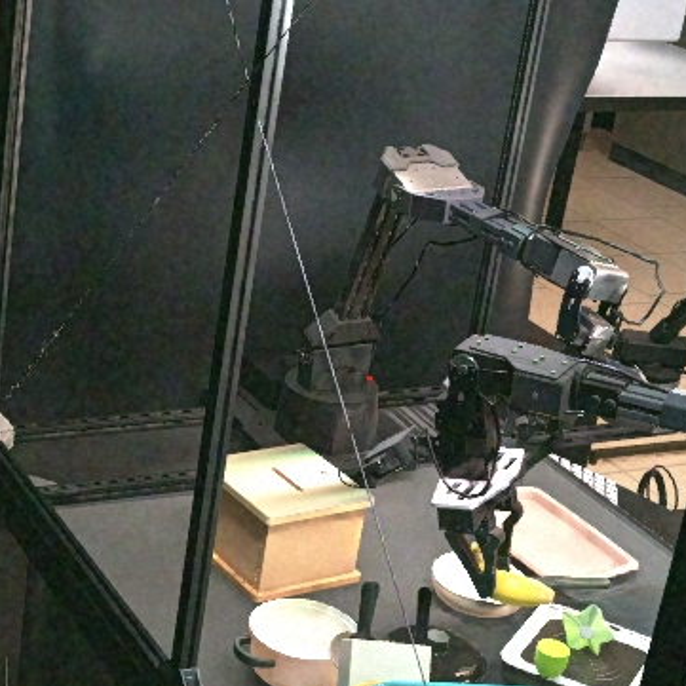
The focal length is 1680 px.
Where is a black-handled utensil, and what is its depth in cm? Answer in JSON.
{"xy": [367, 616], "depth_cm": 158.0}
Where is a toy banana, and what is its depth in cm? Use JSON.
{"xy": [515, 591], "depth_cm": 156.2}
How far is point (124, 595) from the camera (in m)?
1.86
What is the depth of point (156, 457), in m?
2.19
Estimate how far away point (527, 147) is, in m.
2.35
